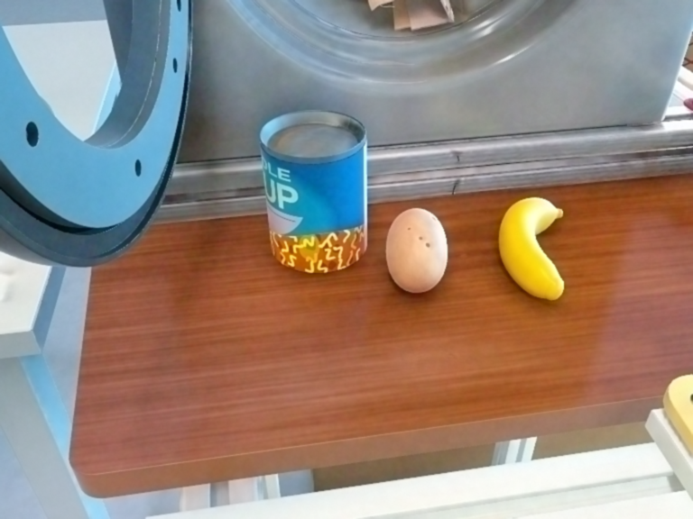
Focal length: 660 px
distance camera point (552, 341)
36.7 cm or so.
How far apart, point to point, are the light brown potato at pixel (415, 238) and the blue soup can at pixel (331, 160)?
My estimate is 6.5 cm.
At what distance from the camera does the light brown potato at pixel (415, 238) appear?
I'd say 38.0 cm.
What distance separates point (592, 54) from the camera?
That's 44.5 cm.
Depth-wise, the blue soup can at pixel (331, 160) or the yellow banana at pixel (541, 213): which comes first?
The blue soup can is closer to the camera.
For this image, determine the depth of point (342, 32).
I'd say 44.1 cm.
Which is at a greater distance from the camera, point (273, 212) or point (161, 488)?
point (273, 212)
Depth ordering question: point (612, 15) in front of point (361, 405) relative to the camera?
Nope
